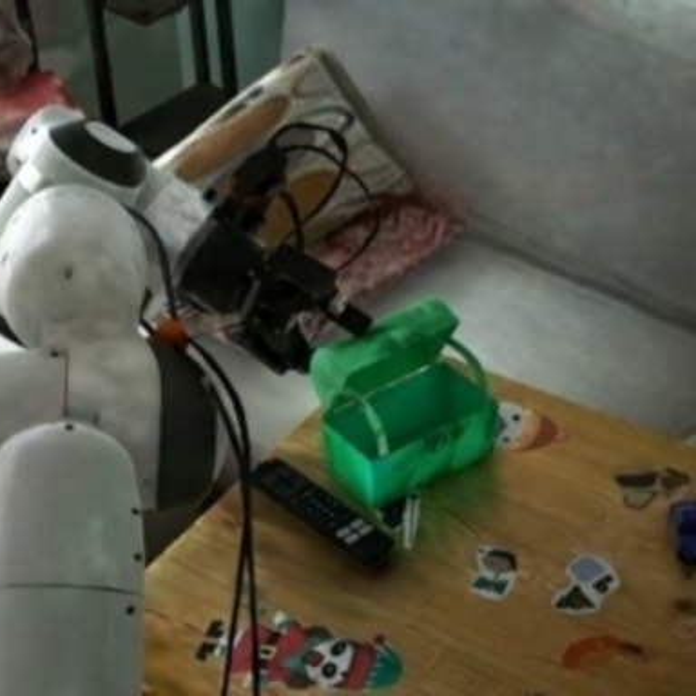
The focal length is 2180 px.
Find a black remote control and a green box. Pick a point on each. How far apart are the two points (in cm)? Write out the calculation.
Black remote control: at (294, 493), depth ~ 186.4 cm
Green box: at (443, 439), depth ~ 186.8 cm
Difference across the image ~ 13.6 cm
Depth difference = 186.8 - 186.4 = 0.4 cm
Distance = sqrt(difference across the image**2 + depth difference**2) = sqrt(13.6**2 + 0.4**2) = 13.6 cm
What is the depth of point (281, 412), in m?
2.826
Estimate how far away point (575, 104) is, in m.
2.913
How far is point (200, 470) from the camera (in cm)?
144.5
